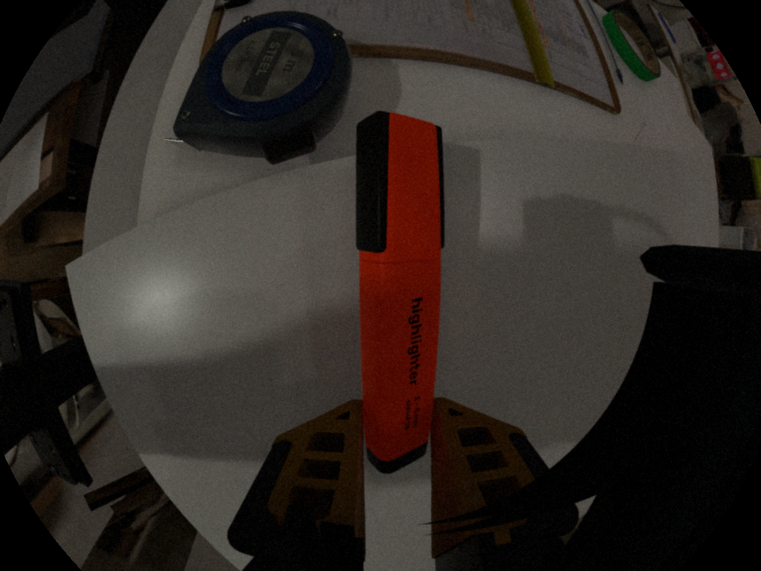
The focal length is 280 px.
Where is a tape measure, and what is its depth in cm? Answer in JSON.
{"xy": [294, 97], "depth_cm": 8.8}
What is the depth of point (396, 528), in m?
0.150
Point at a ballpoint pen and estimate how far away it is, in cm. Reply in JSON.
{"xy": [616, 68], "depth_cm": 14.2}
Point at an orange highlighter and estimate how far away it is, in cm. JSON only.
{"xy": [397, 246], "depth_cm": 7.6}
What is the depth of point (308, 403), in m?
0.127
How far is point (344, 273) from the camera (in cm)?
12.1
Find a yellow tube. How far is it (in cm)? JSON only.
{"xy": [522, 10], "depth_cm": 12.2}
